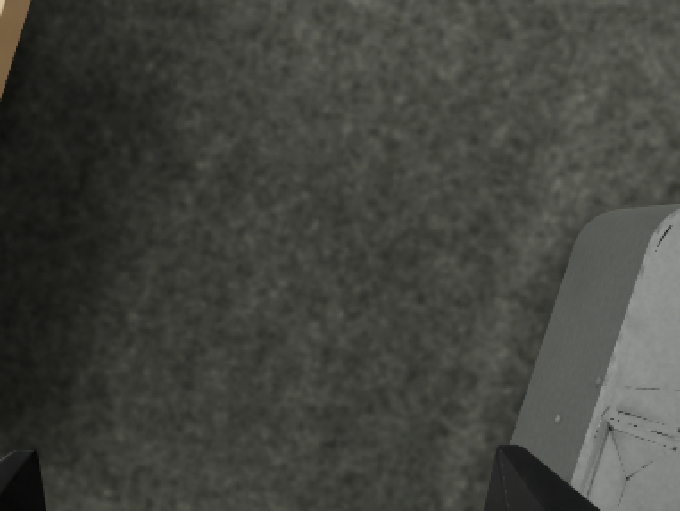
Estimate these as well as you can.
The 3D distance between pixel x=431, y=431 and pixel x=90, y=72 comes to five hundred thirty-nine millimetres.
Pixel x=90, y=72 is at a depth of nine hundred thirty-six millimetres.
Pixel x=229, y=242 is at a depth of nine hundred forty-seven millimetres.
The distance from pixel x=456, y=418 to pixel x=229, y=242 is three hundred twelve millimetres.
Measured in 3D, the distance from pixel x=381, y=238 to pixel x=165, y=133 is two hundred sixty-one millimetres.
